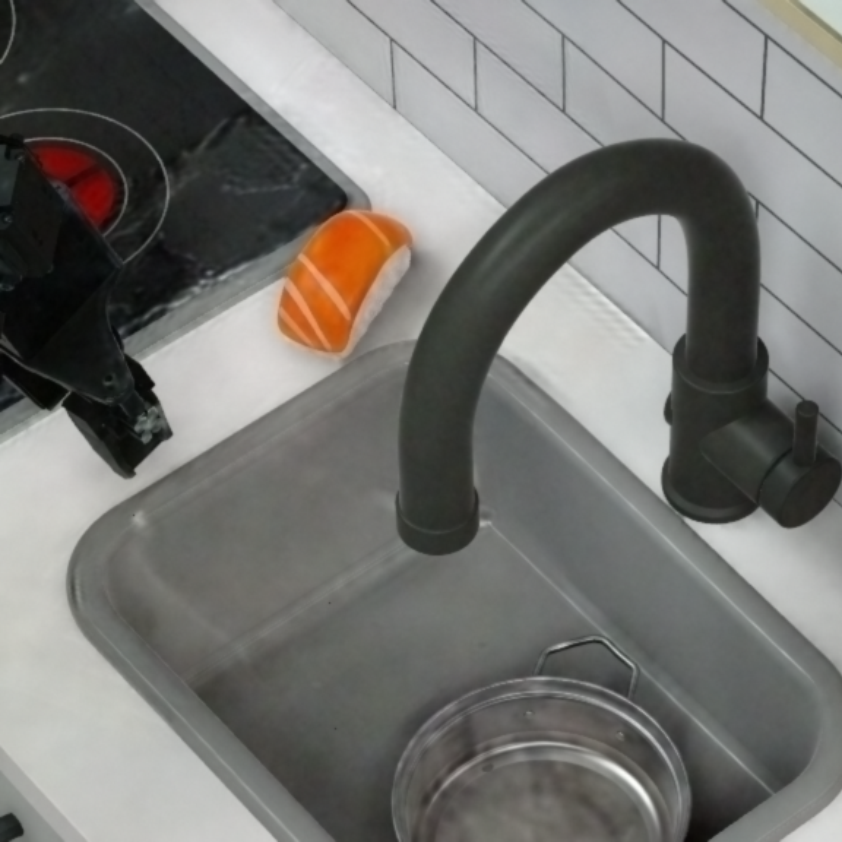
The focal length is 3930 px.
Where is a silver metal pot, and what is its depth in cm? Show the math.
Pixel: (598, 765)
Endpoints: (412, 738), (670, 738)
Apparent size = 670 - 412 = 258 px
Actual size ~ 8.7 cm
Distance = focal length * actual size / apparent size = 3930 * 8.7 / 258 = 132.5 cm
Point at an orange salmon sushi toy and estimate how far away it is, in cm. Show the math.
Pixel: (355, 243)
Endpoints: (296, 346), (384, 215)
Apparent size = sqrt((384 - 296)**2 + (346 - 215)**2) = 158 px
Actual size ~ 5.8 cm
Distance = focal length * actual size / apparent size = 3930 * 5.8 / 158 = 144.3 cm
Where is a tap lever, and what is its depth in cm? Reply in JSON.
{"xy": [800, 488], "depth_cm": 128.8}
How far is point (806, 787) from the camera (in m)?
1.259
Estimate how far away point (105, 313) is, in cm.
125.6
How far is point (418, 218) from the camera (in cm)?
142.9
